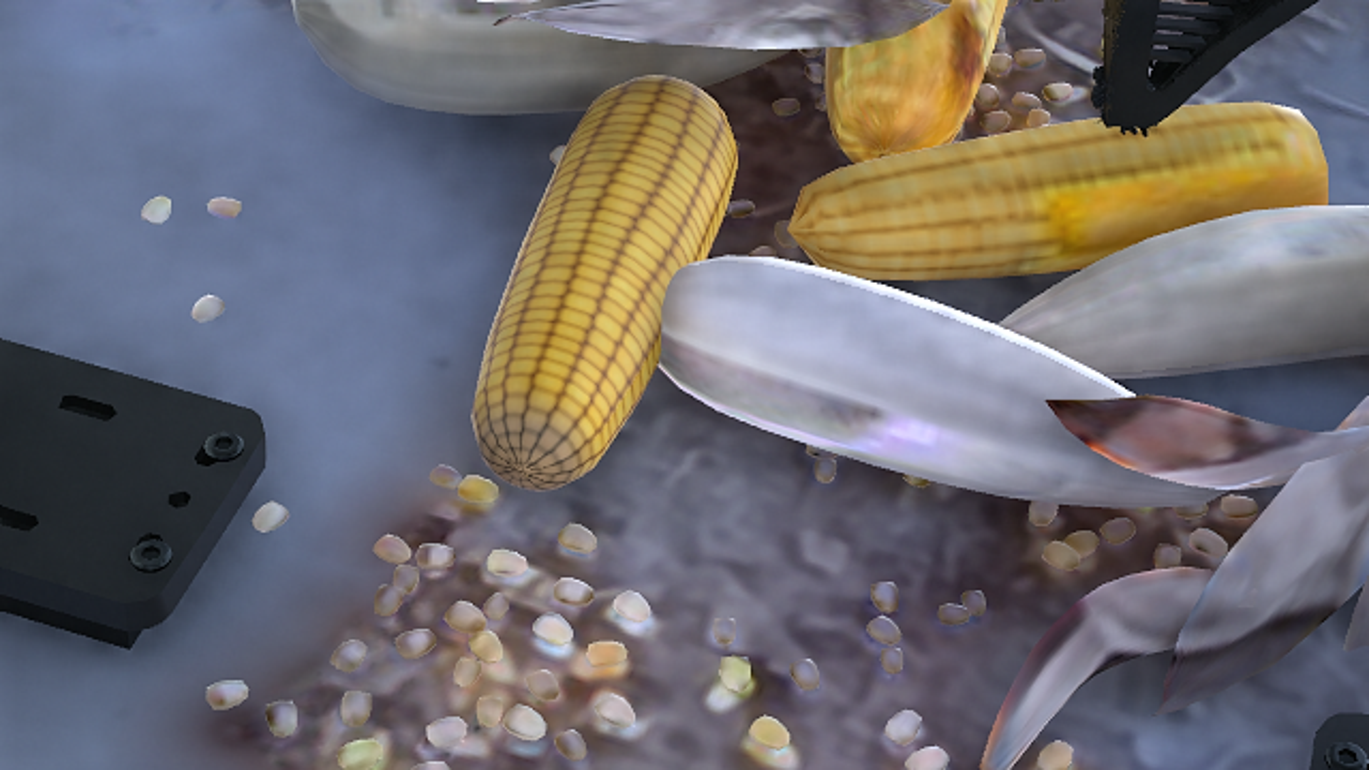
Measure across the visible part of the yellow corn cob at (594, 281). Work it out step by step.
Actual span ~ 4.2 cm
Edge pixels: (520, 248), (660, 310)
Apparent span = sqrt((660 - 520)**2 + (310 - 248)**2) = 153 px
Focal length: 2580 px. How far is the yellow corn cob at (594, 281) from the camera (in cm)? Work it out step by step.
Depth = focal length * actual span / apparent span = 2580 * 4.2 / 153 = 70.8 cm
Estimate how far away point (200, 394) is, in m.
0.646
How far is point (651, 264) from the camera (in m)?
0.666
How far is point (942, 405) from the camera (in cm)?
64.0
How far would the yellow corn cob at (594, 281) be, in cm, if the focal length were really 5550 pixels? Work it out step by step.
Depth = focal length * actual span / apparent span = 5550 * 4.2 / 153 = 152.4 cm
